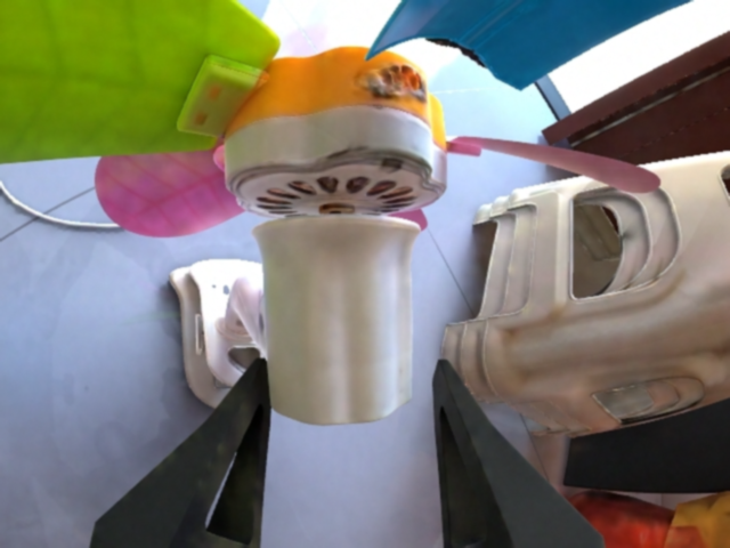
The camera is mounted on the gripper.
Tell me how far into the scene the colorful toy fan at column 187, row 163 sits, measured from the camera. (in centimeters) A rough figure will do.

roughly 13 cm

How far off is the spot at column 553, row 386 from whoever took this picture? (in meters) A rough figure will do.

roughly 0.31 m

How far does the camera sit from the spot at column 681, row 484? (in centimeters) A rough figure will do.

roughly 32 cm

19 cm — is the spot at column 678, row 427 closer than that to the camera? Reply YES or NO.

NO

